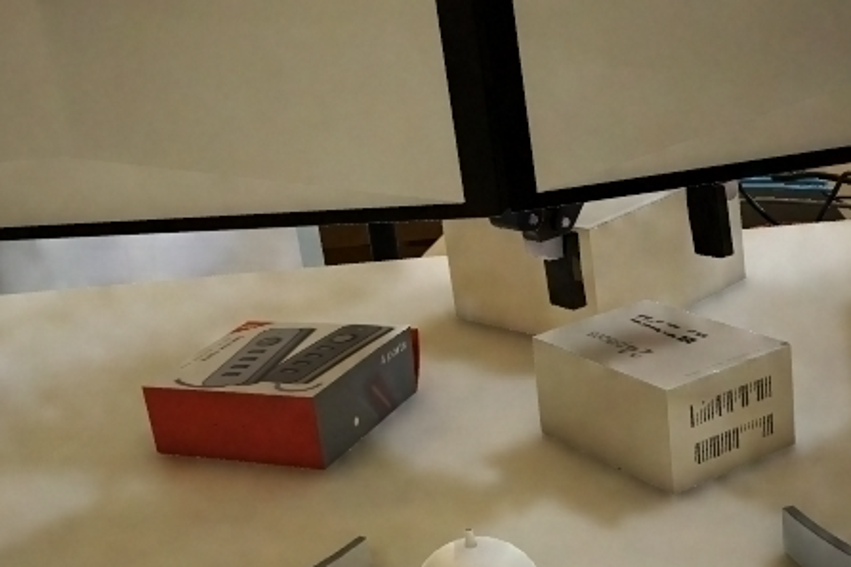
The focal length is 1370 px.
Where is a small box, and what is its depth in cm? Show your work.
Location: (647, 356)
Edge pixels: (538, 403), (793, 390)
Size in pixels = sqrt((793 - 538)^2 + (403 - 390)^2) = 255 px
Real size: about 13.3 cm
Distance from the camera = focal length * real size / size in pixels = 1370 * 13.3 / 255 = 71.5 cm
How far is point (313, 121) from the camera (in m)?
0.456
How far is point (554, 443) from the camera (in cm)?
73.3
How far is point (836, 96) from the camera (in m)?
0.414
